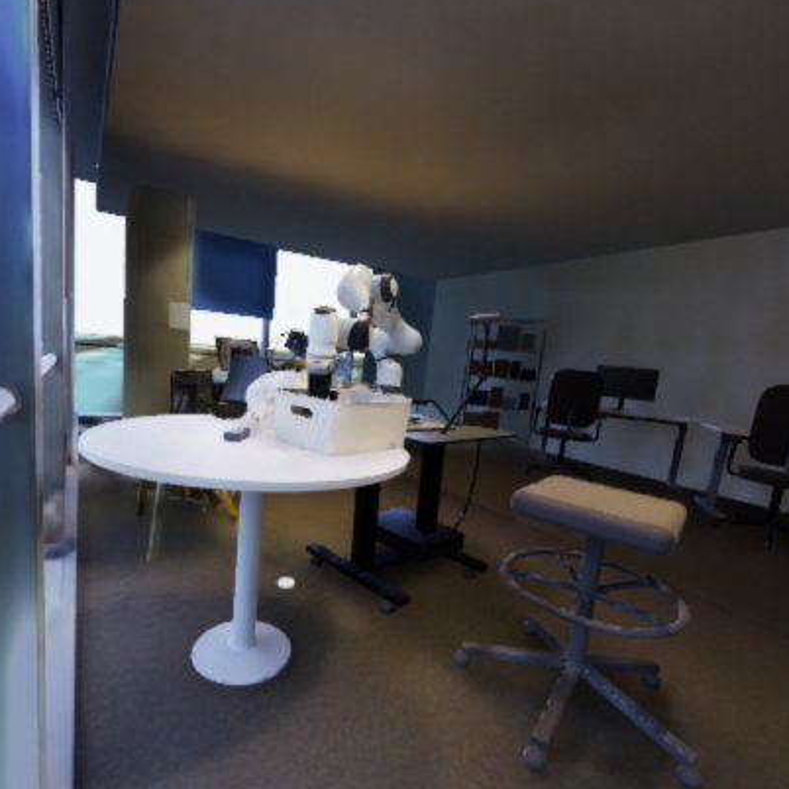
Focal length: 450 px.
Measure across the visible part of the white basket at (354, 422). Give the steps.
True size: about 43.6 cm
Edges: (275, 422), (408, 422)
Apparent size = 408 - 275 = 133 px
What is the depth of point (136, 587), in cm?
189.5
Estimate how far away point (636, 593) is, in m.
2.25
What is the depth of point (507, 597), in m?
2.09
